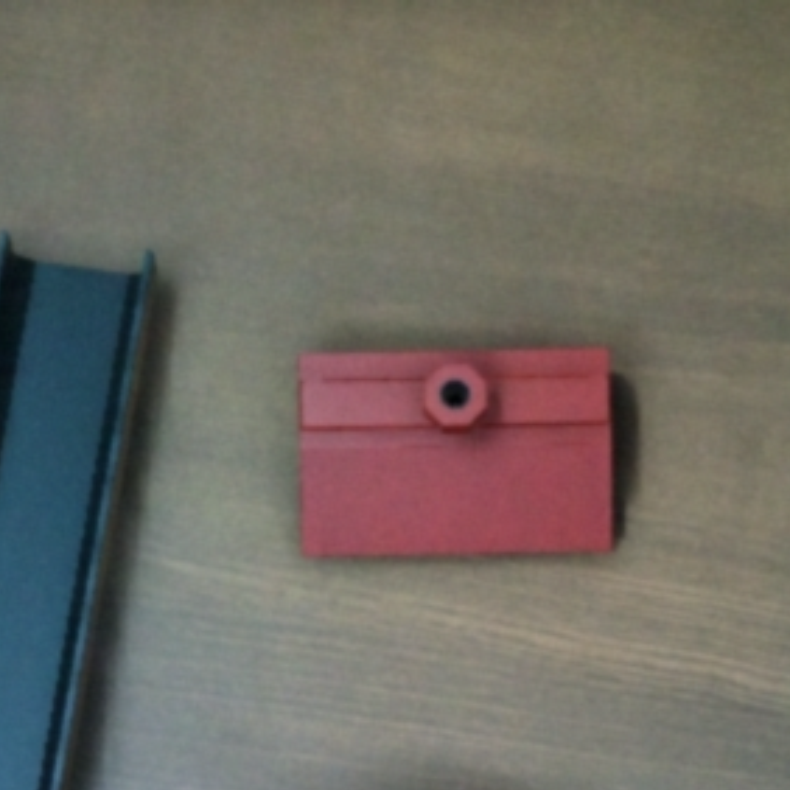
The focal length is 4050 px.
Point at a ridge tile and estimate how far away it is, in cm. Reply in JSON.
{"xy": [382, 444], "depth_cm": 143.1}
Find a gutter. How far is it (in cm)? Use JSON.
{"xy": [82, 396], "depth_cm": 146.4}
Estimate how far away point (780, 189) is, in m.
1.482
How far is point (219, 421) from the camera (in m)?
1.463
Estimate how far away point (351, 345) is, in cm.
147.0
